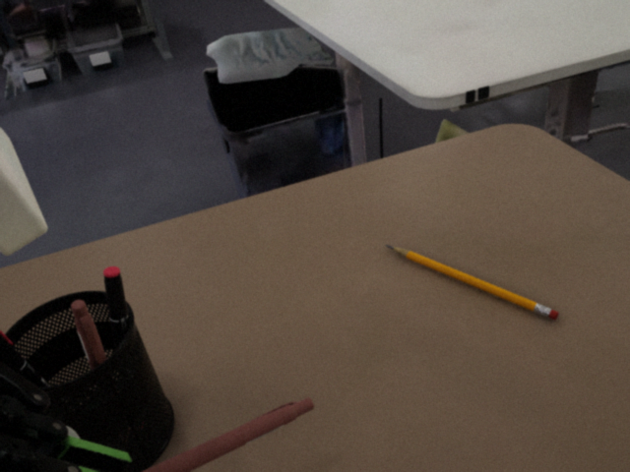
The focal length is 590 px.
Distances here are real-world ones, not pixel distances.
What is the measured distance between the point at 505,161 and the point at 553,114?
42.4 centimetres

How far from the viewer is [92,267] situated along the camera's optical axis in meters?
0.580

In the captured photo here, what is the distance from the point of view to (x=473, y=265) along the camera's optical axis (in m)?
0.516

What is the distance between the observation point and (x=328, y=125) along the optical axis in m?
1.905

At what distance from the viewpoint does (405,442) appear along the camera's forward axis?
383 millimetres

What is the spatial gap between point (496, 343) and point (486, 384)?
4.1 centimetres

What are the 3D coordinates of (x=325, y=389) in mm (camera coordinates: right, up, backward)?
(7, -110, -425)

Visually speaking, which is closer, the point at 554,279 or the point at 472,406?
the point at 472,406

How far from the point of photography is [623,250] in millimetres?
508

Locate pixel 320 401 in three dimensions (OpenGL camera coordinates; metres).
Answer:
(0.004, -0.117, -0.417)

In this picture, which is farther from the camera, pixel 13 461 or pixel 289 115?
pixel 289 115

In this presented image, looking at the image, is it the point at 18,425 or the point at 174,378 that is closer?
the point at 18,425

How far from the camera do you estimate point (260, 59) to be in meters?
1.672

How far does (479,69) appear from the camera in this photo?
2.993ft

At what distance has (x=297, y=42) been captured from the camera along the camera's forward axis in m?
1.682

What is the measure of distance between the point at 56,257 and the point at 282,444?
1.118ft

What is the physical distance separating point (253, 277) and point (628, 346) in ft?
1.001
